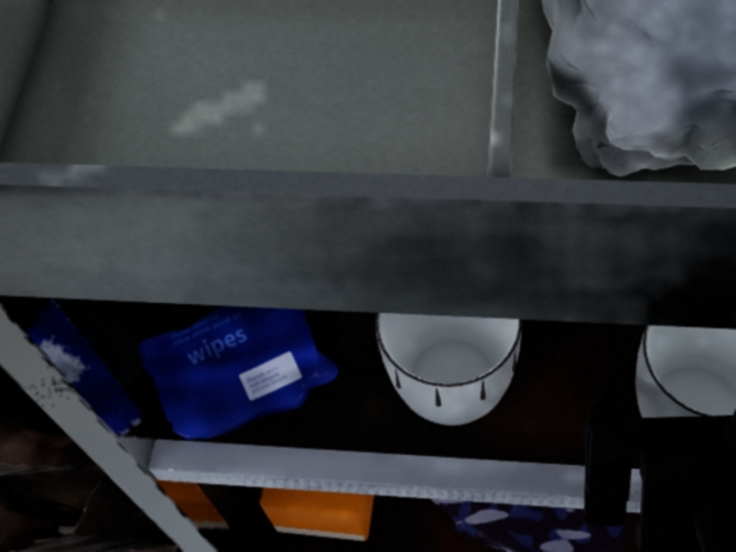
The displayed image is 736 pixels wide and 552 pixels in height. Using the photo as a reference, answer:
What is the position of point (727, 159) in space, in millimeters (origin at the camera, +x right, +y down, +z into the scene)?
(137, -44, 377)

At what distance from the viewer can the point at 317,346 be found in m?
0.630

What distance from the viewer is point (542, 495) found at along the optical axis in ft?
1.857

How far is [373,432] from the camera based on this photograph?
0.597 metres

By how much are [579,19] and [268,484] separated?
336mm

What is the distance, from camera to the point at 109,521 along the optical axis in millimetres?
746

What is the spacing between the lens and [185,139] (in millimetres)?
434

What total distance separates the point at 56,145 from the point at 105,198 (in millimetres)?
115

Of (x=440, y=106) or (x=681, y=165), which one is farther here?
(x=440, y=106)

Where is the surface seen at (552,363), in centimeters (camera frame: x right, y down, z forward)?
(11.3, 5.3, 60.8)

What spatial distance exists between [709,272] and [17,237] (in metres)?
0.246

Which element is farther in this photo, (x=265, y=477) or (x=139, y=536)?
(x=139, y=536)

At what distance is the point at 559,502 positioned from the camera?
0.573 m

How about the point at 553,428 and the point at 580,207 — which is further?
the point at 553,428

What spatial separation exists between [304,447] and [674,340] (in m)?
0.225

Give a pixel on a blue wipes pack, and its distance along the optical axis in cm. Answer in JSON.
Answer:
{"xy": [263, 346], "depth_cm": 61.3}

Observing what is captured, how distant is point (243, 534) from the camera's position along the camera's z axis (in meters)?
0.877

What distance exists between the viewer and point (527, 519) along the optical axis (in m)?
0.836
